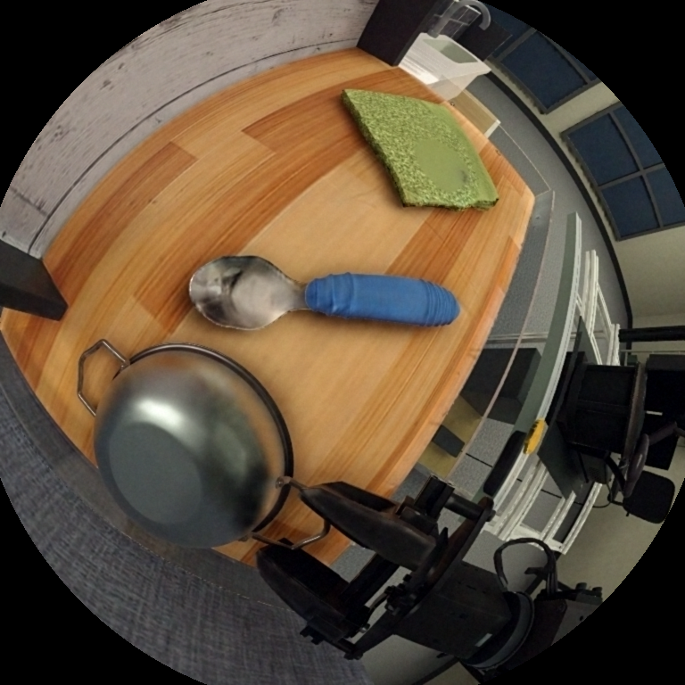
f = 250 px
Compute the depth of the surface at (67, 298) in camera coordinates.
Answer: 2.9in
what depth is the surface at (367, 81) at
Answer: 5.1in
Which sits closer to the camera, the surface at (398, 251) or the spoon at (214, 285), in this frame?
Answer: the spoon at (214, 285)
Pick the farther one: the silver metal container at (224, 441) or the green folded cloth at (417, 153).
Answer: the green folded cloth
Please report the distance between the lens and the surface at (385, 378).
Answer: 4.9in
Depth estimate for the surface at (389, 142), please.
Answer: 4.8in
